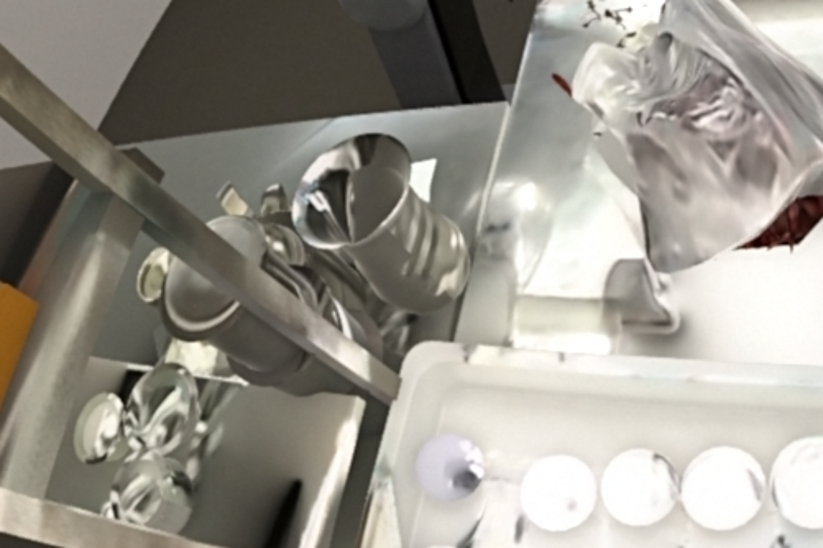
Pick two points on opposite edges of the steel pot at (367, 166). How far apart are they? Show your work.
Physical size ≈ 21.7 cm
Opposite edges: (319, 157), (458, 295)
Size in the image = sqrt((458 - 319)^2 + (295 - 157)^2) = 196 px
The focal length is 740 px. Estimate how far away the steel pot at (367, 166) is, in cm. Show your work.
Distance = focal length * physical size / size in the image = 740 * 21.7 / 196 = 81.9 cm
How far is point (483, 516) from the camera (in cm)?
70.9
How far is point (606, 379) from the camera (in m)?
0.68
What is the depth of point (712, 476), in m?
0.60
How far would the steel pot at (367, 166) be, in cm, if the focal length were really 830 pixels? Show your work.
Distance = focal length * physical size / size in the image = 830 * 21.7 / 196 = 91.9 cm
